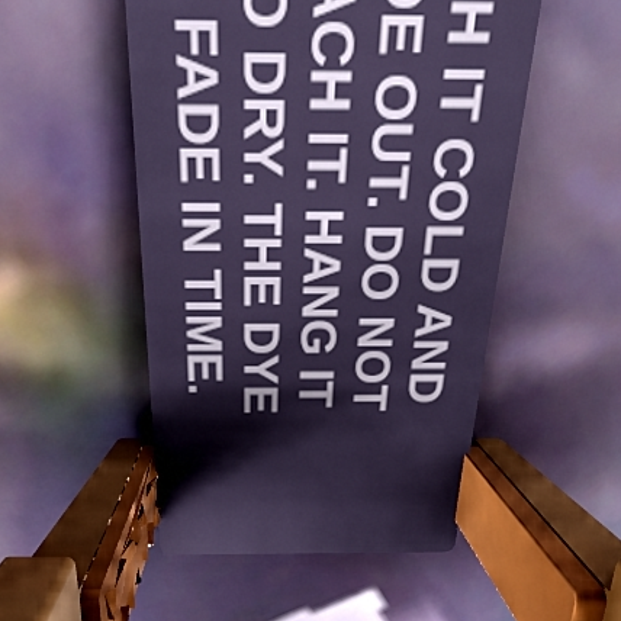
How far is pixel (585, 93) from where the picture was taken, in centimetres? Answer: ~8.4 cm
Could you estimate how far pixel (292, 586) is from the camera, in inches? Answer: ~3.8 in
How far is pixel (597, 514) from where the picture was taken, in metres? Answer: ~0.100 m
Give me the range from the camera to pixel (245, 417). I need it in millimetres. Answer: ~80 mm
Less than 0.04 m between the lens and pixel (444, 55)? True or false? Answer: false
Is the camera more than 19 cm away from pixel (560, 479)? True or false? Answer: false
